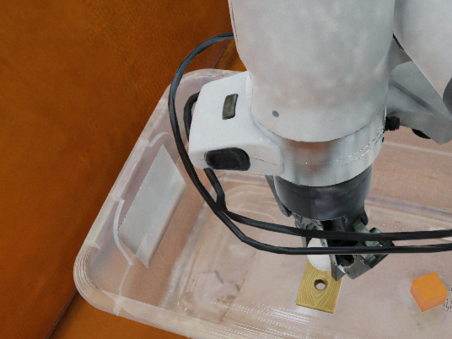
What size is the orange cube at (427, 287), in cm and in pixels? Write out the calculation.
Actual size ≈ 3.2 cm
Edge pixels: (422, 276), (435, 306)
Apparent size = sqrt((435 - 422)^2 + (306 - 276)^2) = 33 px
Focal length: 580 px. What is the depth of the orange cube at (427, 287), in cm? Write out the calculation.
Distance from the camera = focal length * actual size / apparent size = 580 * 3.2 / 33 = 56.2 cm
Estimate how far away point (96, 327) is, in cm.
61.8
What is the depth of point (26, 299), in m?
0.568
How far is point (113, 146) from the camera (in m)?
0.613
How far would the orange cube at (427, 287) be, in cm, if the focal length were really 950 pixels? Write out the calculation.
Distance from the camera = focal length * actual size / apparent size = 950 * 3.2 / 33 = 92.1 cm
